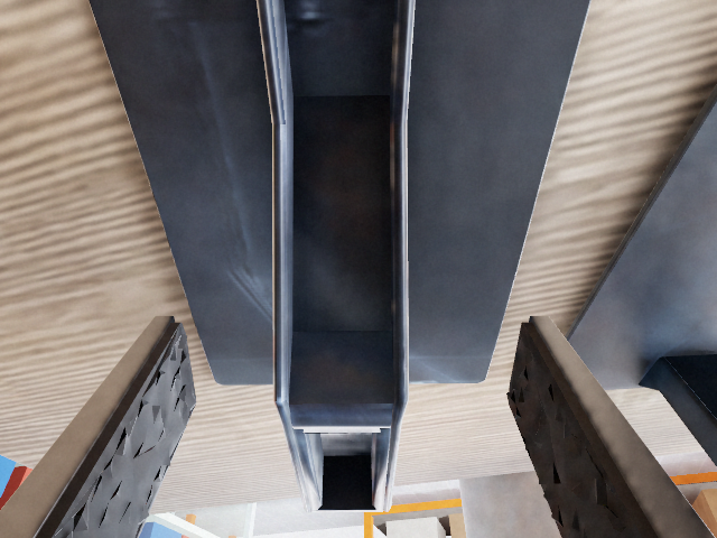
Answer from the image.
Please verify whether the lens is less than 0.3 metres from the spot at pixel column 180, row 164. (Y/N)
Y.

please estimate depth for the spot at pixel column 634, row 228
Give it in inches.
About 5.7 inches from the camera.

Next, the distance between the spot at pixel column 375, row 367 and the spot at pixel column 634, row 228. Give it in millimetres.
roughly 92 millimetres

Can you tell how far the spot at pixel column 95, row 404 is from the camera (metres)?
It's about 0.081 metres away.

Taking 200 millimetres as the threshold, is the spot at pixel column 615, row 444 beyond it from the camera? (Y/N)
N.

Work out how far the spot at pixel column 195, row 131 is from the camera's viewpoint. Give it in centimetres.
Its depth is about 12.4 centimetres.

